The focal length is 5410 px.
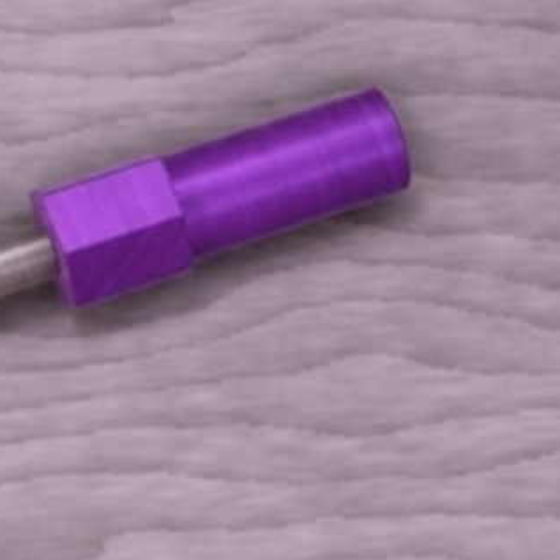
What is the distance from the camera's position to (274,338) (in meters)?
0.594

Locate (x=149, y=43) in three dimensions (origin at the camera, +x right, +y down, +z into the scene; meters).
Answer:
(-0.015, -0.027, 0.608)

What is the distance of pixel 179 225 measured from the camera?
585 mm

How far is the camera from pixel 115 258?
58.5cm

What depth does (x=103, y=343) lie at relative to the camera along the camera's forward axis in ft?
1.943

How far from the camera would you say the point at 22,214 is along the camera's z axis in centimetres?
59.8

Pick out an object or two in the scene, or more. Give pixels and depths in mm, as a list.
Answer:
- pin [113,216]: 584 mm

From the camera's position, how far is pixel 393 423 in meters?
0.590

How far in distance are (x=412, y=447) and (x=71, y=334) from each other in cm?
3.9

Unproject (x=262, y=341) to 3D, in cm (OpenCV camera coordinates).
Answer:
(-0.2, 0.7, 59.3)

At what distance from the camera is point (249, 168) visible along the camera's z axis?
0.588 metres

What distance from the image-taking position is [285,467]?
58.7 cm

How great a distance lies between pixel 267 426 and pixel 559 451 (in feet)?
0.105
